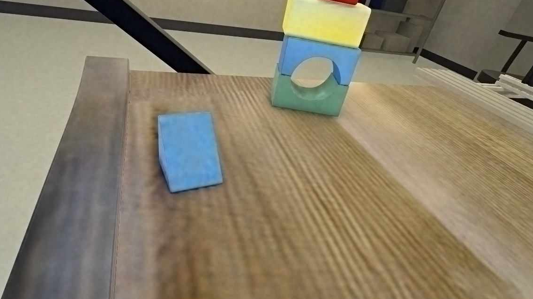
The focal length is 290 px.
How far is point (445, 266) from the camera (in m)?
0.145
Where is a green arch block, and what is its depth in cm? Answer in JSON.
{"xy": [328, 103], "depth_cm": 25.9}
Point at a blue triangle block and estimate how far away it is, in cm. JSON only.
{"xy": [191, 137], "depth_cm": 16.1}
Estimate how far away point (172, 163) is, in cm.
15.5
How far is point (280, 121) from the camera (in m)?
0.242
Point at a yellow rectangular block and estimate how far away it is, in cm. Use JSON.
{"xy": [329, 18], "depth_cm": 21.9}
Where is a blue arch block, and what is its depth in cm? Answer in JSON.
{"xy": [342, 69], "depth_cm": 24.1}
